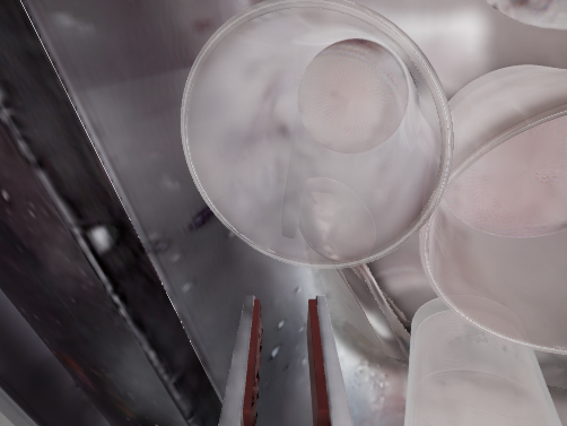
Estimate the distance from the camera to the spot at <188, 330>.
The spot at <188, 330> sits about 0.145 meters away.
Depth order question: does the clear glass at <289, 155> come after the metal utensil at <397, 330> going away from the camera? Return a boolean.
false
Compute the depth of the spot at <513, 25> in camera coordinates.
I'd say 0.128 meters.
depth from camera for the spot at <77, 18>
Its depth is about 0.099 meters.
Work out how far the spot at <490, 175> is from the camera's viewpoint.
Depth: 0.118 meters.
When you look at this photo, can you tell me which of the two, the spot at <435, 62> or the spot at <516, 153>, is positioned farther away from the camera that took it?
It would be the spot at <435, 62>.
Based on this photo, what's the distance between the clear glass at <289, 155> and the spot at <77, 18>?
I'd say 0.084 meters.
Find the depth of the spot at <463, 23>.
Somewhere near 0.133 meters.
